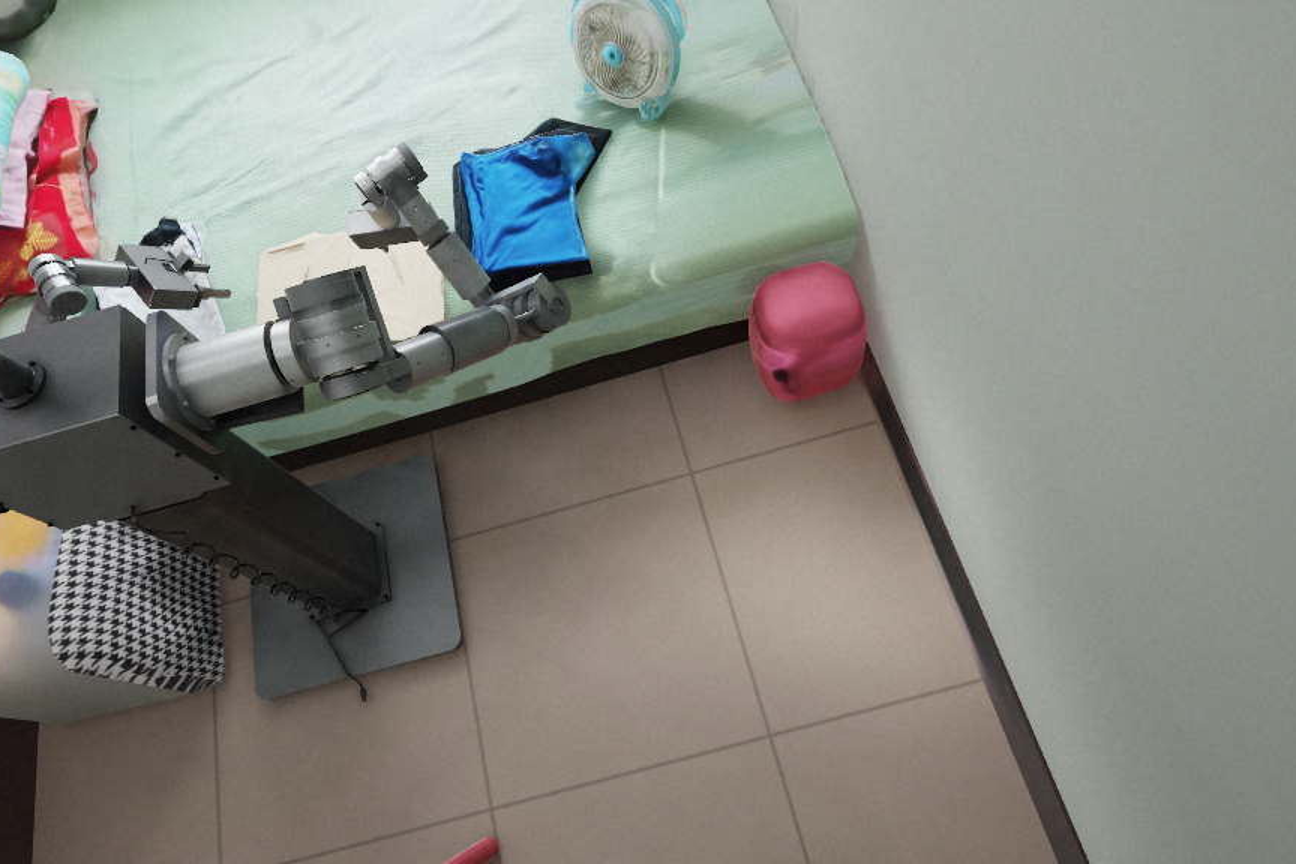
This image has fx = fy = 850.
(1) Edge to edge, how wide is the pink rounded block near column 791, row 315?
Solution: approximately 0.8 feet
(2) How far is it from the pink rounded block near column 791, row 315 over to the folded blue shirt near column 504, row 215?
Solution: approximately 2.0 feet
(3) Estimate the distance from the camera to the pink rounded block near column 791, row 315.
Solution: approximately 5.6 feet
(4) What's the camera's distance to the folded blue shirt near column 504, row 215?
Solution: approximately 5.6 feet
